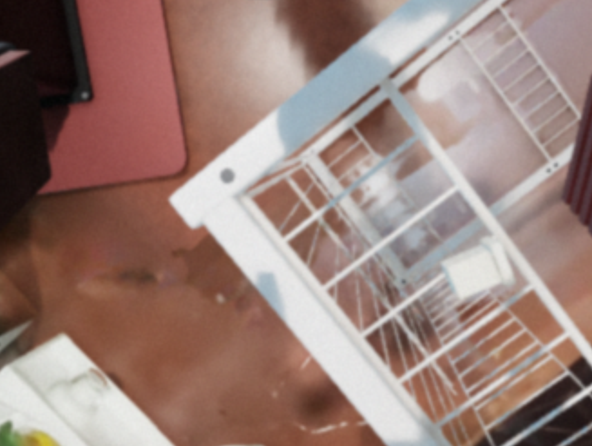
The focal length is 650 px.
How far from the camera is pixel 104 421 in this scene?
3.450ft

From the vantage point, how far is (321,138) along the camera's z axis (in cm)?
108.3

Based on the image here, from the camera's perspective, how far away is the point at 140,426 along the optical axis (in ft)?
3.71

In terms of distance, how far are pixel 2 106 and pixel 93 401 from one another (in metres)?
1.05

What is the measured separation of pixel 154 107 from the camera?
1090 mm

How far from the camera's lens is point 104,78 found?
3.580ft

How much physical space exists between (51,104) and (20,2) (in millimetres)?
202

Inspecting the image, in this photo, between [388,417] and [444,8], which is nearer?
[444,8]

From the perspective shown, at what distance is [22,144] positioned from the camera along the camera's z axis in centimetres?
10.0

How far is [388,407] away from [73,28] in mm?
973

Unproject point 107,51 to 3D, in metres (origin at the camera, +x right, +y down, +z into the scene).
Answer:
(-0.310, -0.280, 1.087)

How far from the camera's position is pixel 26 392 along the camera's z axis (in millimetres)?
959

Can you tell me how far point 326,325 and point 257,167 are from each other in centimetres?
7.4

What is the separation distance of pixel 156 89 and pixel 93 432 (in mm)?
562

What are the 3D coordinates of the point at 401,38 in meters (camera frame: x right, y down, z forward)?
(0.042, -0.073, 0.263)

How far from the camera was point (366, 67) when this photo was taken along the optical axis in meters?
0.27

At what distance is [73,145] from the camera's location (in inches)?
43.55

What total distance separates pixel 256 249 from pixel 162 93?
0.87m

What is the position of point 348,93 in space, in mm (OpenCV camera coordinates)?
(21, -52, 266)
